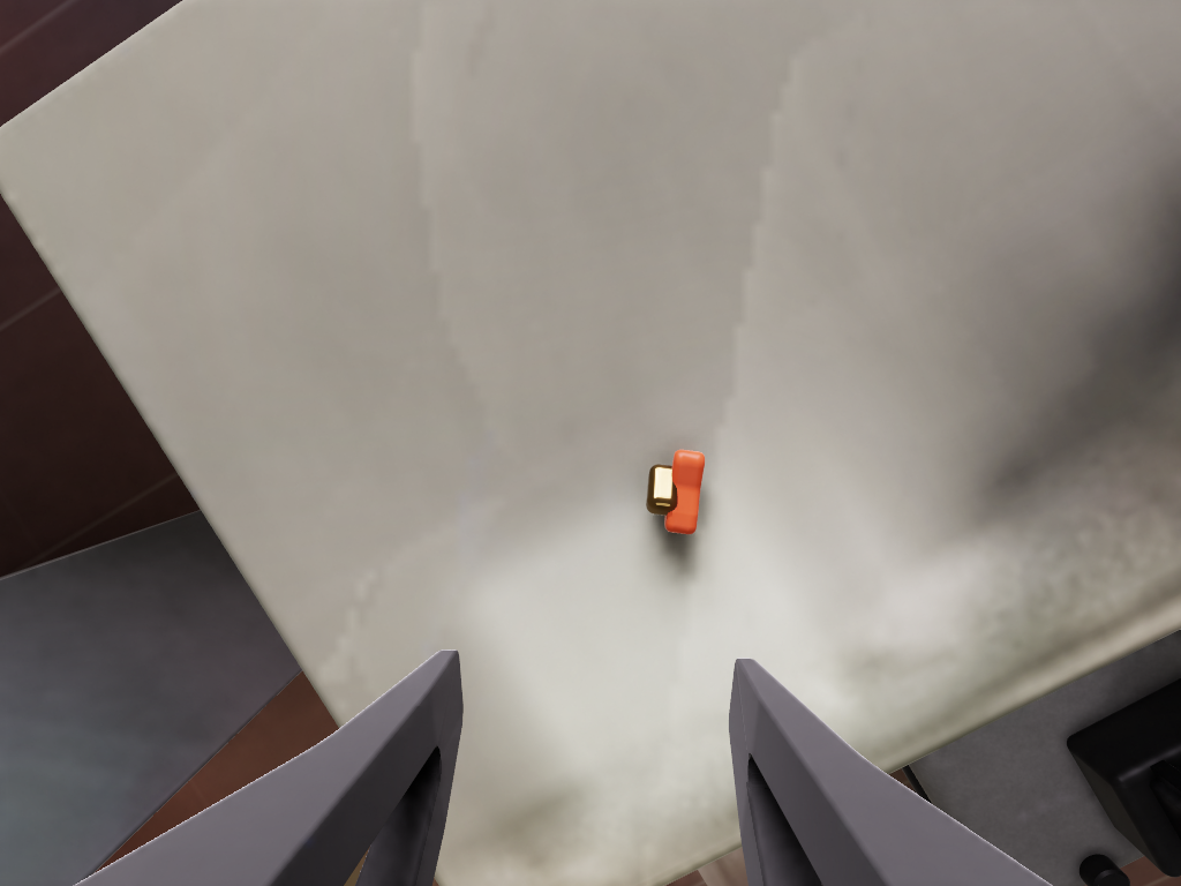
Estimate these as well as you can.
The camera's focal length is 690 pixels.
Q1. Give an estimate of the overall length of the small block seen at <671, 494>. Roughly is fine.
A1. 0.02 meters

